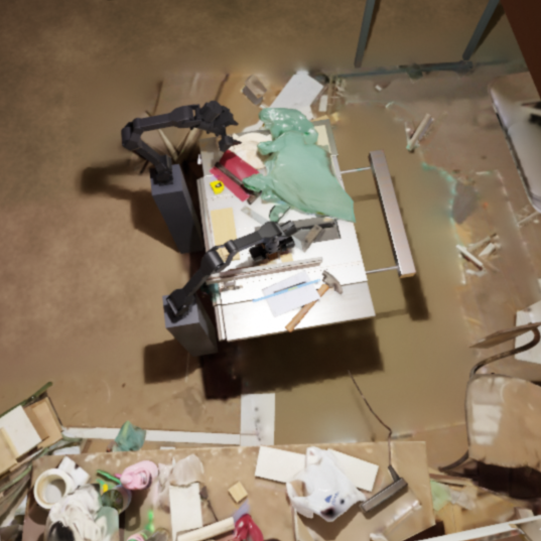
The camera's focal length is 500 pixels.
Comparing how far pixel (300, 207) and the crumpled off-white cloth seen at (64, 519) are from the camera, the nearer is the crumpled off-white cloth seen at (64, 519).
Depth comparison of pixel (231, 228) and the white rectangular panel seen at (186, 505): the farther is pixel (231, 228).
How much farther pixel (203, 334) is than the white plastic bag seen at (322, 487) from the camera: 0.50m.
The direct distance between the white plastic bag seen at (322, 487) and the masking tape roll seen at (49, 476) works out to 1.00m.
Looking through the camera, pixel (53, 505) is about 1.73m away.
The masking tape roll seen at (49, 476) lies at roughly 1.84m from the camera.
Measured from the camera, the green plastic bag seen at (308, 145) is 2.11m away.
